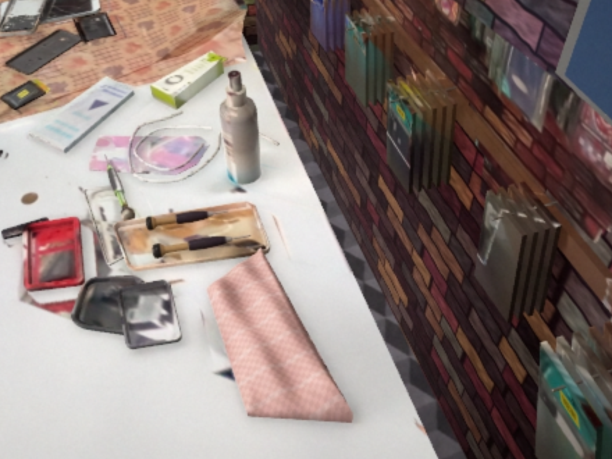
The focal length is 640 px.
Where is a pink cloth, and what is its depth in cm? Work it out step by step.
Pixel: (277, 338)
Edge pixels: (233, 375), (308, 333)
Size in the image = sqrt((308 - 233)^2 + (375 - 333)^2) = 86 px
Physical size: about 9.2 cm
Distance from the camera = focal length * physical size / size in the image = 640 * 9.2 / 86 = 68.5 cm
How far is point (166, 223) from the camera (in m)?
0.830
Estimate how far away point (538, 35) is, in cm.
78.8
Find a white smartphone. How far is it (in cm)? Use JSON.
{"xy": [81, 4], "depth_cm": 123.8}
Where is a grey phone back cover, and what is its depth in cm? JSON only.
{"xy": [29, 59], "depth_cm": 112.5}
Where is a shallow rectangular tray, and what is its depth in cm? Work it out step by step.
Pixel: (135, 251)
Edge pixels: (121, 248), (262, 226)
Size in the image = sqrt((262 - 121)^2 + (248 - 226)^2) = 143 px
Physical size: about 18.3 cm
Distance from the camera = focal length * physical size / size in the image = 640 * 18.3 / 143 = 81.9 cm
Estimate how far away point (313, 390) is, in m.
0.644
